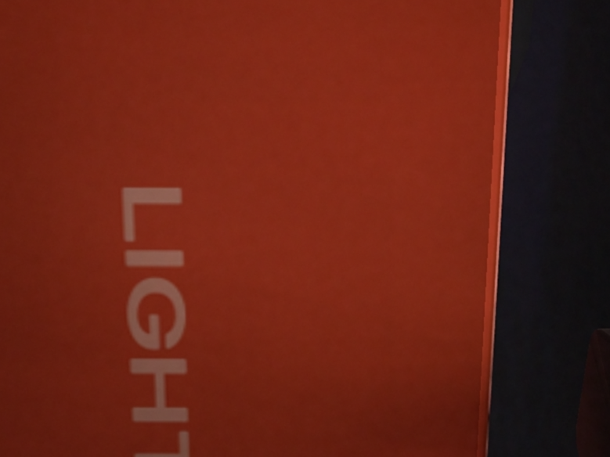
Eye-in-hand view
The z-distance from the camera to the surface at <467, 175> is 80 millimetres.
A string stretched from the surface at <467, 175> to the surface at <149, 409> would measure 35 millimetres.
From the viewpoint of this photo, the surface at <203, 115> is 79 millimetres away.
Seen from the camera, the surface at <158, 296> lies at a depth of 83 millimetres.
The distance from the surface at <203, 115> to the surface at <261, 342> is 21 millimetres.
